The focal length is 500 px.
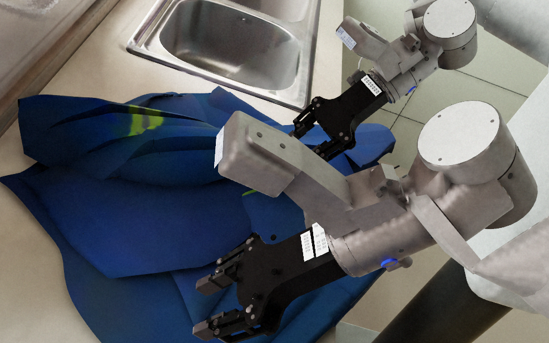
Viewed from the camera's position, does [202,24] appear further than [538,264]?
Yes

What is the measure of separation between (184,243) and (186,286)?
0.059 metres

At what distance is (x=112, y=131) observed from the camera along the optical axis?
0.751m

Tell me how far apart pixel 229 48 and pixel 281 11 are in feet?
1.143

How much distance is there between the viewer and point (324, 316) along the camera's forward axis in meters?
0.741

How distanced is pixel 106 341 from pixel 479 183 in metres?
0.487

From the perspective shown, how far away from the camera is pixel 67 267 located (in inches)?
26.33

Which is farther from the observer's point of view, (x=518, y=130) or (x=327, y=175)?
(x=518, y=130)

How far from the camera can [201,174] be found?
78.9 centimetres

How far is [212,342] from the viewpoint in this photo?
65.5cm

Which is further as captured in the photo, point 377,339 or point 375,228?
point 377,339

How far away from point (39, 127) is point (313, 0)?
1.079 metres

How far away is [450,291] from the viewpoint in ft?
2.826

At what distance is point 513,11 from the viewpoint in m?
0.828

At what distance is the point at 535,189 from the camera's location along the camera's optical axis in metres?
0.367

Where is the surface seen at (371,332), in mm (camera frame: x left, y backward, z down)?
(-277, -1420, 458)

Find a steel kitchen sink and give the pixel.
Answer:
[246,49]

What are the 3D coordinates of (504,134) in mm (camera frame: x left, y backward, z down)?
(-151, -327, -24)
